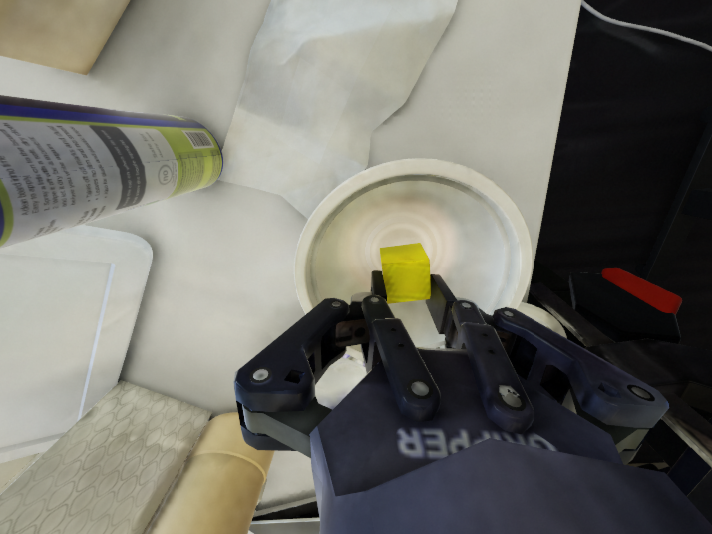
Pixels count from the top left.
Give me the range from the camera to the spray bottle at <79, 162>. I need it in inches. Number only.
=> 4
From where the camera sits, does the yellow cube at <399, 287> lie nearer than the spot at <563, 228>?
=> yes
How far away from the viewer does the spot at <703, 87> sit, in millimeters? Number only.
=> 739
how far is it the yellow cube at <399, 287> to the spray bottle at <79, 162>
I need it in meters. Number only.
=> 0.15
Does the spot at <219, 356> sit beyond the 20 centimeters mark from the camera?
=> yes
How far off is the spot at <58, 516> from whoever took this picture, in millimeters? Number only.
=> 220
